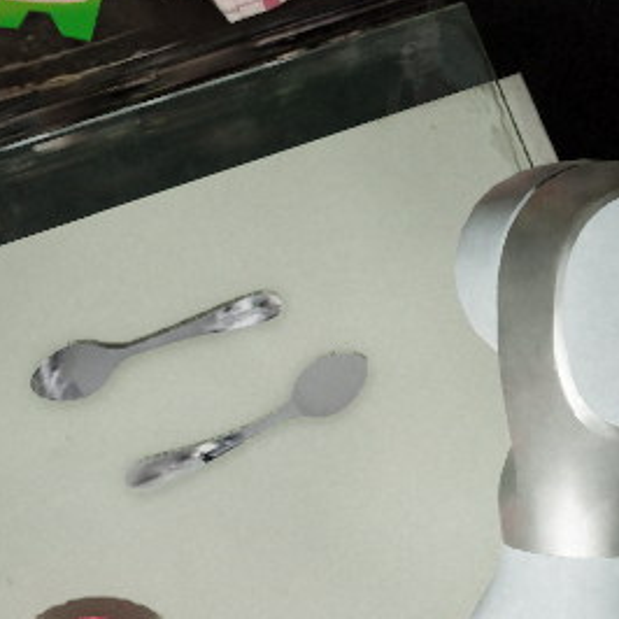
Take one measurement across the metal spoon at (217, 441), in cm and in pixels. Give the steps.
Actual size ≈ 18.4 cm
Endpoints: (128, 486), (367, 366)
Apparent size = √((367 - 128)² + (486 - 366)²) = 267 px
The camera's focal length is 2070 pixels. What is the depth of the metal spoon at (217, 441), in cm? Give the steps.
Distance = focal length · actual size / apparent size = 2070 · 18.4 / 267 = 142.7 cm
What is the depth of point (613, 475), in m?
0.807
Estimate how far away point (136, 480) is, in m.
1.406
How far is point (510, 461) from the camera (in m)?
0.848
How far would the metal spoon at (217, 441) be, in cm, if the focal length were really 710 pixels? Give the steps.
Distance = focal length · actual size / apparent size = 710 · 18.4 / 267 = 48.9 cm
